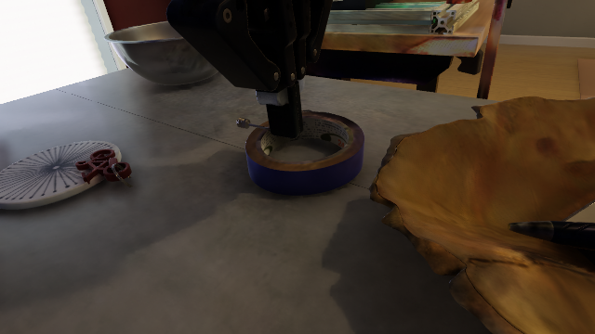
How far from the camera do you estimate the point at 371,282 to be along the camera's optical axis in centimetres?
17.3

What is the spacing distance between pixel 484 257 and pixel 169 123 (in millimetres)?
346

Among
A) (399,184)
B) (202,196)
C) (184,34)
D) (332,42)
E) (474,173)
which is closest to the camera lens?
(184,34)

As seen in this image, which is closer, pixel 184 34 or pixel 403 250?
pixel 184 34

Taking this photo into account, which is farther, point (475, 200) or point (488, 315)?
point (475, 200)

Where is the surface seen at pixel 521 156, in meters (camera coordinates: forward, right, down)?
(0.199, 0.136, -0.007)

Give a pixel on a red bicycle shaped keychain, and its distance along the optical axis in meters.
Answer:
[112, 167], 0.263 meters

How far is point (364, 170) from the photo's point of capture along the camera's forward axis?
0.264m

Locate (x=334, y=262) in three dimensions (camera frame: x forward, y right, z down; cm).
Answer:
(18.6, 2.1, 5.4)

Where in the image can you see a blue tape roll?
(294, 173)

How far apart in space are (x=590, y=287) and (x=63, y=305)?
0.243 m

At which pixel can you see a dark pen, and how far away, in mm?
(549,231), 134 mm

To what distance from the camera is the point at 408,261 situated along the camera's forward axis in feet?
0.599

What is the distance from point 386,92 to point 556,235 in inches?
11.98

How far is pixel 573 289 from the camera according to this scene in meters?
0.119

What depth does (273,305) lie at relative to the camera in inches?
6.50

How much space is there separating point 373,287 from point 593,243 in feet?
0.307

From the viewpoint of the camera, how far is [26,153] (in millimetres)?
339

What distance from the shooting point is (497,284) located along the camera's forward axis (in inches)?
4.47

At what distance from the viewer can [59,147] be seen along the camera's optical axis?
12.81 inches
